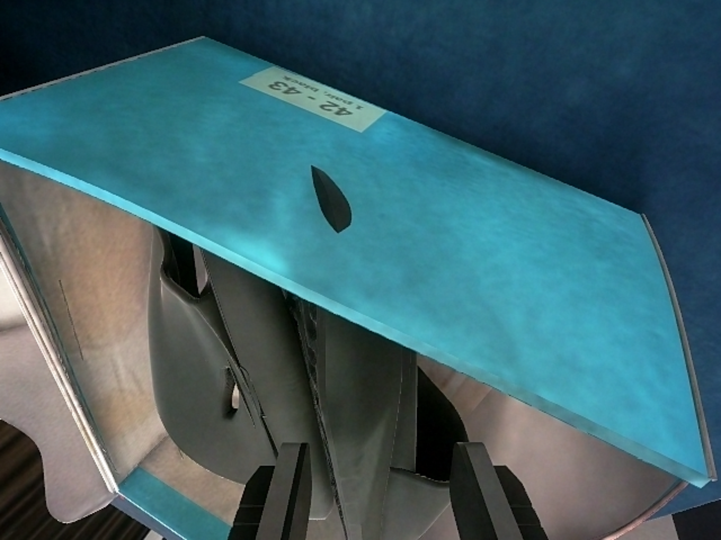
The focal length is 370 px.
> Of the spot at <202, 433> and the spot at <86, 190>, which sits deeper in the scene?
spot at <202, 433>
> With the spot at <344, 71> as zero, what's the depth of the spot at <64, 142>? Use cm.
-5.3
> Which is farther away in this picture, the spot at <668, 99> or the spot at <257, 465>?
spot at <257, 465>
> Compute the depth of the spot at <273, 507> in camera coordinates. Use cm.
7.9
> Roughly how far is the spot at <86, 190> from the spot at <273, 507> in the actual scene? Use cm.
8.6
